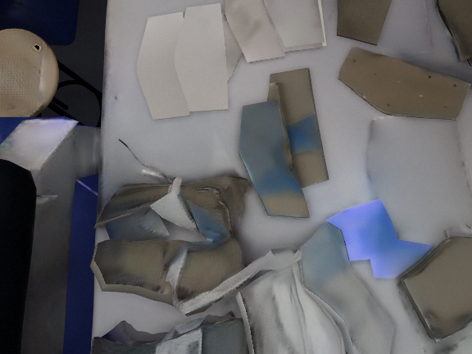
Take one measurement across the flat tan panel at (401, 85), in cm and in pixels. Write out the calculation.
Actual size ≈ 9.1 cm
Edge pixels: (392, 115), (409, 64)
Size in pixels = √((409 − 392)² + (115 − 64)²) = 54 px
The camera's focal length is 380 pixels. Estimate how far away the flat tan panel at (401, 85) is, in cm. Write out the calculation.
Distance = focal length × actual size / size in pixels = 380 × 9.1 / 54 = 64.0 cm
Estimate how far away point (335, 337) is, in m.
0.551
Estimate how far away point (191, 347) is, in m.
0.511
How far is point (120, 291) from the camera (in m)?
0.536
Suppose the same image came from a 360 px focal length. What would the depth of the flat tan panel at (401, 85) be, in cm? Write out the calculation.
Distance = focal length × actual size / size in pixels = 360 × 9.1 / 54 = 60.7 cm
